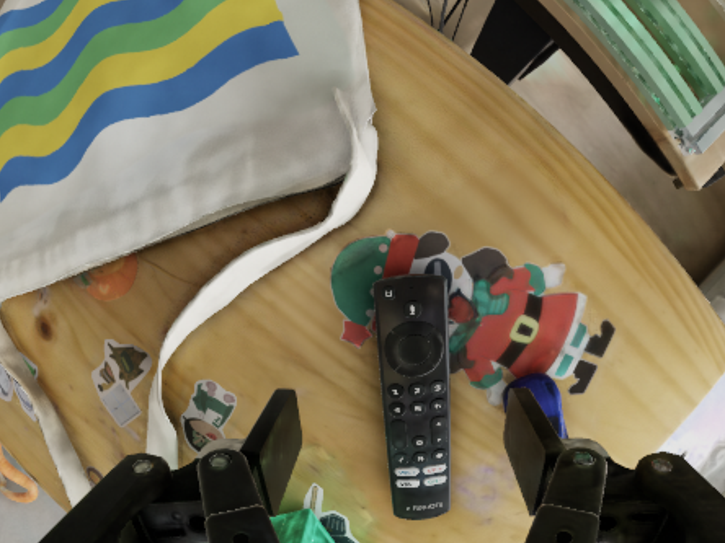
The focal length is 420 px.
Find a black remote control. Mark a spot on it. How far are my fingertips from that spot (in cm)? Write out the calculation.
Where the fingertips would meet: pixel (402, 406), depth: about 13.5 cm
Black remote control: pixel (418, 483), depth: about 22.7 cm
Forward = object depth - fingertip depth = 22.7 - 13.5 = 9.2 cm
Right of the fingertips: about 1.0 cm
Down from the fingertips: about 7.5 cm
Straight-line distance = sqrt(forward^2 + right^2 + down^2) = sqrt(9.2^2 + 1.0^2 + 7.5^2) = 11.9 cm
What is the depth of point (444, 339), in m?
0.211
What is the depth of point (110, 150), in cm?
19.5
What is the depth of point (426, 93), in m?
0.197
